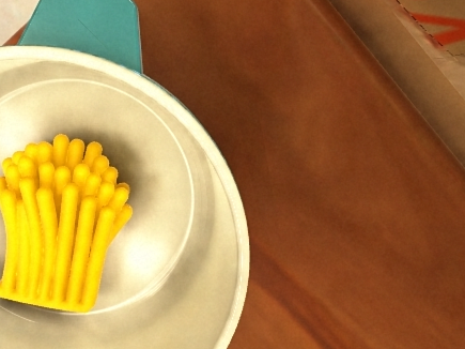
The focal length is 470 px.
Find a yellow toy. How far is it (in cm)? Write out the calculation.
Pixel: (56, 206)
Edges: (40, 306), (73, 140)
Span in the image = sqrt((73 - 40)**2 + (306 - 140)**2) = 169 px
Real span ~ 6.4 cm
Distance from the camera = focal length * real span / span in the image = 470 * 6.4 / 169 = 17.8 cm
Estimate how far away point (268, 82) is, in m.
0.19
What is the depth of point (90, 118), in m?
0.19
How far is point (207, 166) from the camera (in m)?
0.18
